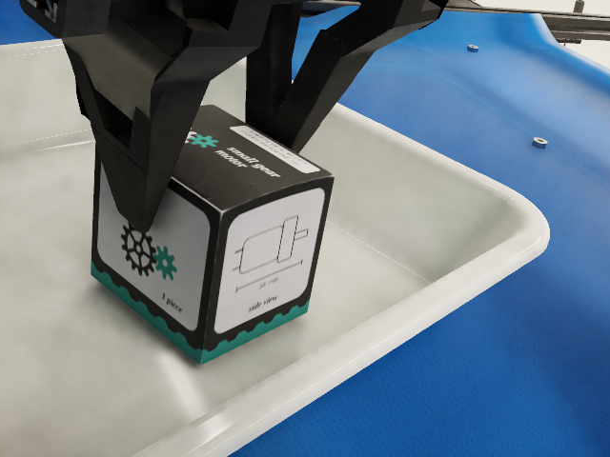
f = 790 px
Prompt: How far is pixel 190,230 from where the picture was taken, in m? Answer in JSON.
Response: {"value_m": 0.223}

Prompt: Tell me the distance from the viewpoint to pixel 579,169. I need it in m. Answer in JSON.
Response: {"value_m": 0.446}

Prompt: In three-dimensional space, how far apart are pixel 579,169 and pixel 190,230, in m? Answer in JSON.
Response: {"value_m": 0.294}

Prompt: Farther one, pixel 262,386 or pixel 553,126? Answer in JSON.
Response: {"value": "pixel 553,126"}

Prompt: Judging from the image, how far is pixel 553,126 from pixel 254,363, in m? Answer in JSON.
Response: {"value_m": 0.329}

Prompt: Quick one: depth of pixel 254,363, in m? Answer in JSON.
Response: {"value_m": 0.246}

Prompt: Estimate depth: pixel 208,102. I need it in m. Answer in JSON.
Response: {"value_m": 0.378}

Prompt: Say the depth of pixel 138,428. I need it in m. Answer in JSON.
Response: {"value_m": 0.215}

